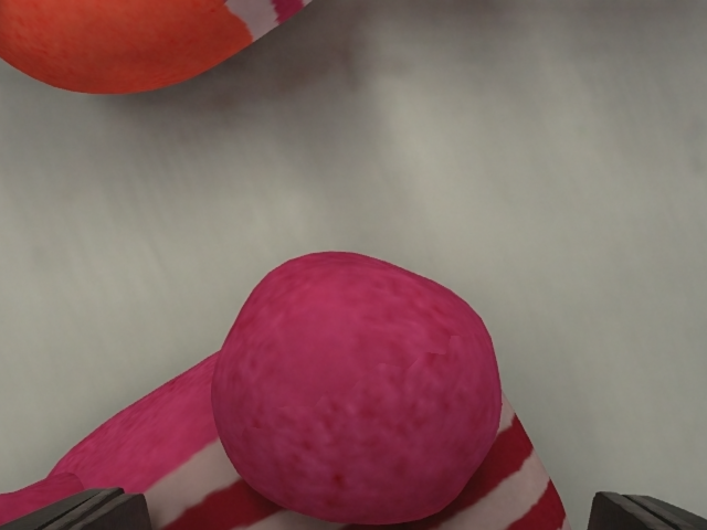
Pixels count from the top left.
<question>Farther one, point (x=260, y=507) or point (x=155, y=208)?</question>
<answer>point (x=155, y=208)</answer>
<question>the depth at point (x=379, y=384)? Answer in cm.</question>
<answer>10.1 cm</answer>
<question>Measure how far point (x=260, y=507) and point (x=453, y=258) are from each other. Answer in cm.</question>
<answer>7.4 cm</answer>
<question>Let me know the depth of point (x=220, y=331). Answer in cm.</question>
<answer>19.0 cm</answer>
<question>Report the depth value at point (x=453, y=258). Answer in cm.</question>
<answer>19.0 cm</answer>
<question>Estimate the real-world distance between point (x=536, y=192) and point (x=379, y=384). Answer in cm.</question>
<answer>10.0 cm</answer>
